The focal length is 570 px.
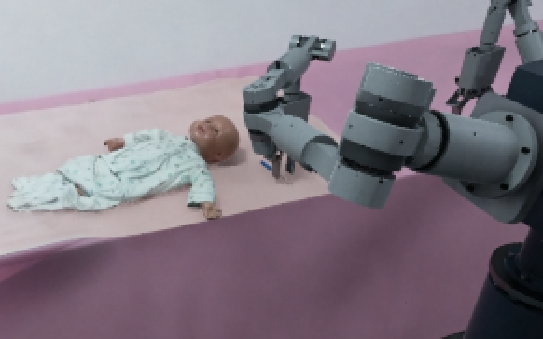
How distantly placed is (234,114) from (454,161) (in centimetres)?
109.3

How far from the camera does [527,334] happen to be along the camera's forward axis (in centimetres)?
108.1

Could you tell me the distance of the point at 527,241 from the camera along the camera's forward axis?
1072 mm

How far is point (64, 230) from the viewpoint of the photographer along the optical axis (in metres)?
1.240

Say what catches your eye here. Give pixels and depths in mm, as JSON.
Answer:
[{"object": "baby doll", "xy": [148, 166], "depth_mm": 1383}]

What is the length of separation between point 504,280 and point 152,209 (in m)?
0.725

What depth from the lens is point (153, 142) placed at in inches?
57.76

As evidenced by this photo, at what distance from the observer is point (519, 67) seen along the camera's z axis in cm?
88.4

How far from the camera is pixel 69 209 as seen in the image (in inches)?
51.48

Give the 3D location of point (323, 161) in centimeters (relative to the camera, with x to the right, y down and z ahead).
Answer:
(6.5, -1.1, 82.0)

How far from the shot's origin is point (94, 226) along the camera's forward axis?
1.262 metres

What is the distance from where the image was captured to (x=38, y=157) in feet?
4.912

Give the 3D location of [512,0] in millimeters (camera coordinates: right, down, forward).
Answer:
(542, -393, 1504)

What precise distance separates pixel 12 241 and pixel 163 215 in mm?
350
